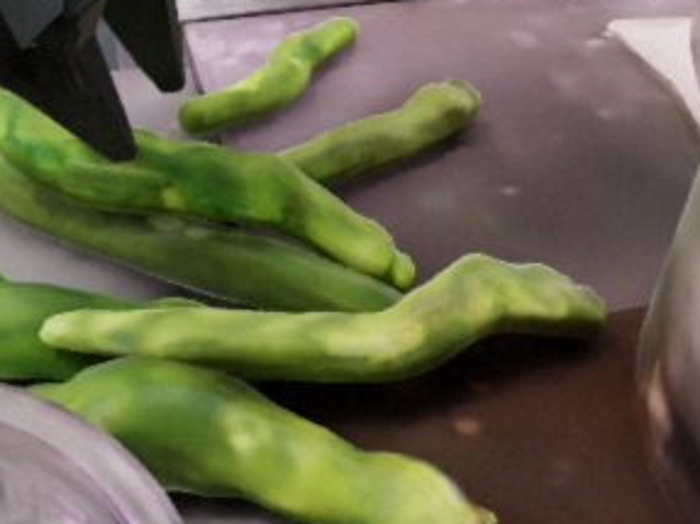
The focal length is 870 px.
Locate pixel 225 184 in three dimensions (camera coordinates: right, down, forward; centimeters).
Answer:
(-5.0, -3.1, 34.1)

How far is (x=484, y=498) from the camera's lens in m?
0.308

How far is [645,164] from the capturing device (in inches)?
18.04

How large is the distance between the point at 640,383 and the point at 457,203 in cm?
12.7

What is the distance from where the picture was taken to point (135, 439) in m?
0.272

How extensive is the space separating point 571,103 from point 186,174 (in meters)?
0.254

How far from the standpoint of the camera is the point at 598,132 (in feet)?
1.569

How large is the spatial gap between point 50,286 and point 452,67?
0.974 ft

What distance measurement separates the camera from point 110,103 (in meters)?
0.300

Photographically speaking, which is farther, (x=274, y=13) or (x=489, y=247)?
(x=274, y=13)

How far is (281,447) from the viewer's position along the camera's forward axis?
0.285 metres

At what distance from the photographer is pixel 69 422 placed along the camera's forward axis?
0.752 feet

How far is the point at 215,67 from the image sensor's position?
0.511m

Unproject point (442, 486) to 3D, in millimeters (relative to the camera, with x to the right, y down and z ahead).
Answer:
(28, 68, 275)

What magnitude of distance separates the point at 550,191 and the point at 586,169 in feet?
0.097

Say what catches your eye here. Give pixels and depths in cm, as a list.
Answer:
- green pepper [8,115]: 35.6 cm
